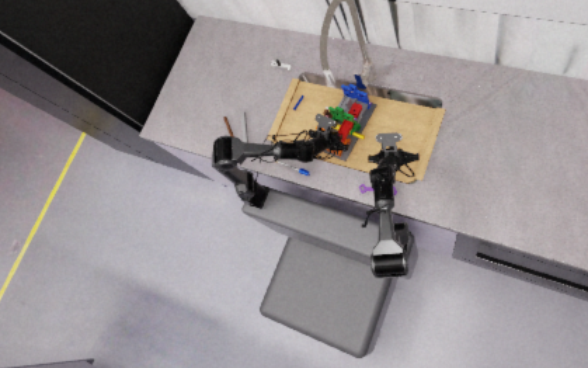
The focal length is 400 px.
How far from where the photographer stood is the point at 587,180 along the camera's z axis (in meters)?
1.217

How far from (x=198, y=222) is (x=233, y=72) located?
3.649 feet

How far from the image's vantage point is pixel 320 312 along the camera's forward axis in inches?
71.47

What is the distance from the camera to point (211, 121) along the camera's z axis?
5.934 feet

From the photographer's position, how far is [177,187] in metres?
2.750

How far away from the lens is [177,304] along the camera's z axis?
8.110 feet

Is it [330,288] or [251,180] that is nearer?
[251,180]

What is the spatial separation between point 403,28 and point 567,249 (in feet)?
3.170

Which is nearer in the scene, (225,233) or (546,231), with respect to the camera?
(546,231)

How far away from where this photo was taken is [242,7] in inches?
71.86

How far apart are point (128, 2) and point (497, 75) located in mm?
1511

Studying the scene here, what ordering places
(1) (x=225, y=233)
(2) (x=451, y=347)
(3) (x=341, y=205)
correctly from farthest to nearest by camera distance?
(1) (x=225, y=233) → (2) (x=451, y=347) → (3) (x=341, y=205)

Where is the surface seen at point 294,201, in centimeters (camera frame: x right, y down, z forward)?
(0.6, 7.3, 162.7)

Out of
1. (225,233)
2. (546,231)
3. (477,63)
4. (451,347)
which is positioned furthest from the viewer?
(225,233)

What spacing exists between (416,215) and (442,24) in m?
0.683

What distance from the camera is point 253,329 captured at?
7.418 ft

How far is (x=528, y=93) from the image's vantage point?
4.509 feet

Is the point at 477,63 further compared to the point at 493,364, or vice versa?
the point at 493,364

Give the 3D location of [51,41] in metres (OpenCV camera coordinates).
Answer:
(-0.851, -0.503, 1.530)

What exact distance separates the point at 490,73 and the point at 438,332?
1.261 meters

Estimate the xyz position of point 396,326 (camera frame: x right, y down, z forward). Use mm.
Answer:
(536, 741, 2005)

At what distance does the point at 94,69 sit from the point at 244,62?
59.9cm

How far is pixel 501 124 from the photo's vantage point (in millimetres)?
1372
